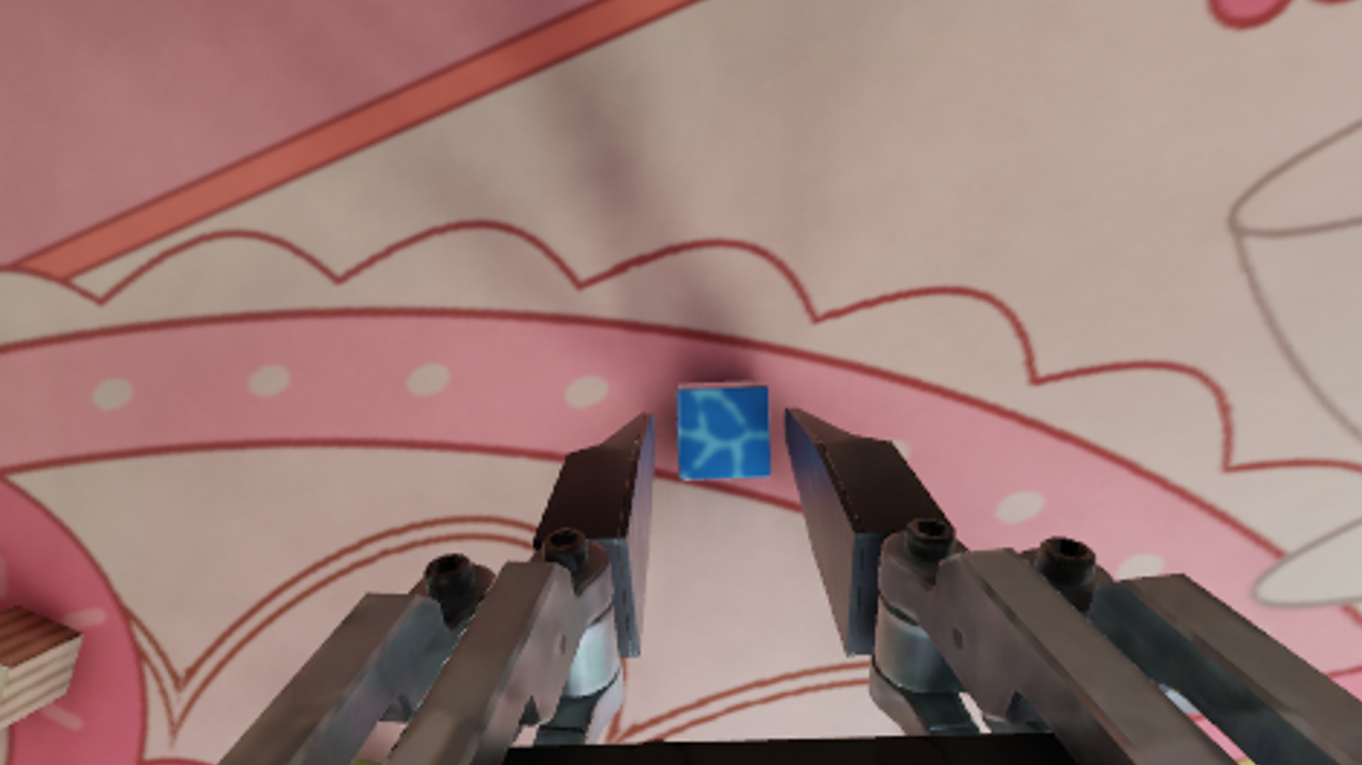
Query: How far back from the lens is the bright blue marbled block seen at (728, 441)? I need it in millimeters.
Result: about 133 mm
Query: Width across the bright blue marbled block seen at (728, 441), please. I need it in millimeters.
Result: about 20 mm
